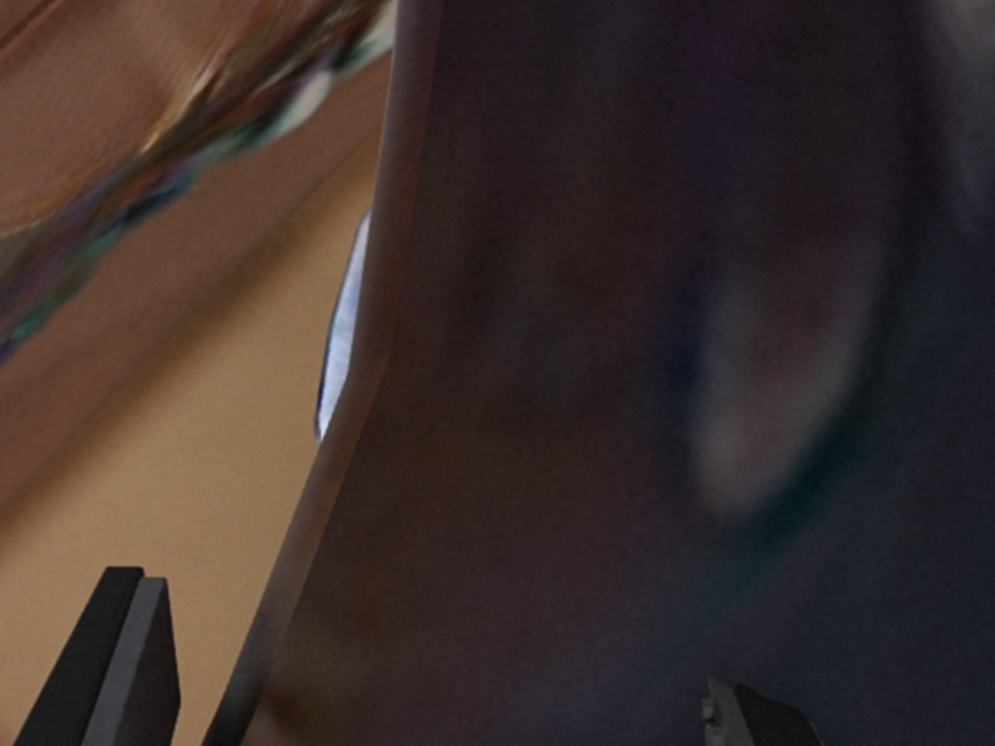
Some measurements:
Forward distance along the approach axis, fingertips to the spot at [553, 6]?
6 millimeters
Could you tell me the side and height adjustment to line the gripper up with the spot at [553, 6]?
right: 14 millimeters and up: 73 millimeters
